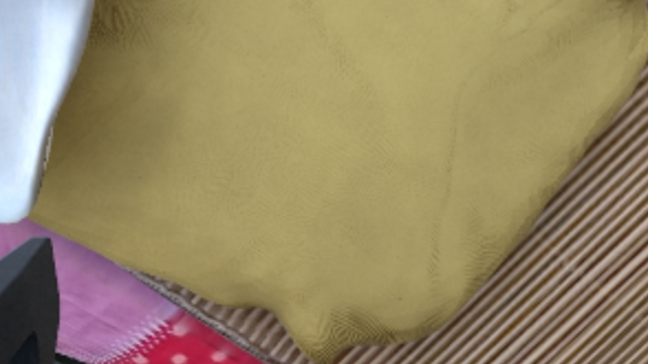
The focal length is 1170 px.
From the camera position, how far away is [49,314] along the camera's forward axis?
16.8cm

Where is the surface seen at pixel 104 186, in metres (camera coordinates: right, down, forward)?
(-0.085, 0.002, 0.452)

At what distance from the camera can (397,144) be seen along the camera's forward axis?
0.47 m

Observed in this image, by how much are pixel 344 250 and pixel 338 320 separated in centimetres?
4.0

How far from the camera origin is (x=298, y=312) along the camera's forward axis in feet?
1.67

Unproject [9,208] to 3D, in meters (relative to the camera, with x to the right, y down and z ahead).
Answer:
(-0.096, 0.008, 0.357)

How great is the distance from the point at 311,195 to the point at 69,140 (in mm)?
100

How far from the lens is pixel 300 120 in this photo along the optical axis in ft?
1.49

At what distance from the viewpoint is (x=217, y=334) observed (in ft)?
1.79

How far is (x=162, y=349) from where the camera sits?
545 mm

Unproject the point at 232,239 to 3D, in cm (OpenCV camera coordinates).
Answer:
(-3.7, 2.3, 47.6)

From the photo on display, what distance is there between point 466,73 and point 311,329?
5.25 inches

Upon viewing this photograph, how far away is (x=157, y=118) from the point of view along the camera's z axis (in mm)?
441

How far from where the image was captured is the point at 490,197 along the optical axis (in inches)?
19.81

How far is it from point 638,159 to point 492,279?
8.9cm

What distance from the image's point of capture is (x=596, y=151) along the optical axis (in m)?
0.55
